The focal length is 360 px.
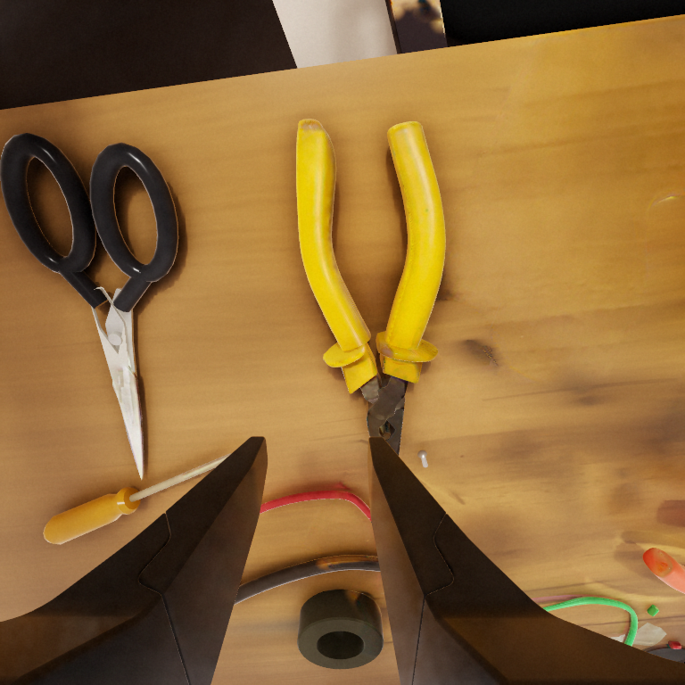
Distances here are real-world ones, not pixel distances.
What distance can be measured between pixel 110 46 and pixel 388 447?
9.17 inches

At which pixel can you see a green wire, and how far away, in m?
(572, 603), 0.243 m

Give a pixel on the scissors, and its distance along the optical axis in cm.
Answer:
(120, 153), 13.0 cm

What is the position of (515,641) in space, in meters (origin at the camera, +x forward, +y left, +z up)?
(0.041, -0.020, -0.034)

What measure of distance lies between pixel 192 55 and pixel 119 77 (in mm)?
66

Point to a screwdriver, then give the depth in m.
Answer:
[75, 523], 0.200 m

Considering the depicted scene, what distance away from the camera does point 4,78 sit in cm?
14.7

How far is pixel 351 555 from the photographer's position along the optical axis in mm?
228

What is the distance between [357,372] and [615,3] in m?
0.438

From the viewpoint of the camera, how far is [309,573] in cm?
22.6

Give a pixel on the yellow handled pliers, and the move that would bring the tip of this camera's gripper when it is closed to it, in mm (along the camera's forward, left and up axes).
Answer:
[416,294], offset (37, -37, 51)

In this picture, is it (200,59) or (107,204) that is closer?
(107,204)

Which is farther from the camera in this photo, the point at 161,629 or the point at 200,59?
the point at 200,59

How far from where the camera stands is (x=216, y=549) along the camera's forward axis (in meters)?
0.071

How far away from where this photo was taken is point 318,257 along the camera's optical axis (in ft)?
0.451

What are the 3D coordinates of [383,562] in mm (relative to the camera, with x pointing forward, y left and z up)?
(82, -9, -50)

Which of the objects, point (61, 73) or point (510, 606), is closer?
point (510, 606)

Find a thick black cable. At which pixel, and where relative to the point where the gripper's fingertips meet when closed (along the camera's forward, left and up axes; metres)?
(365, 564), offset (0.118, -0.022, -0.106)

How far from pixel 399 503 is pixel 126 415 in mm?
165

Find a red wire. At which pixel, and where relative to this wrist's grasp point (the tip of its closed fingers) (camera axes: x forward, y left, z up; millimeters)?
[306, 495], offset (100, 13, -55)

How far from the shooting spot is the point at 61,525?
7.93 inches

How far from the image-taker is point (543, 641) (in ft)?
0.135

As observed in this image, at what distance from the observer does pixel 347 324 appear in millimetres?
148
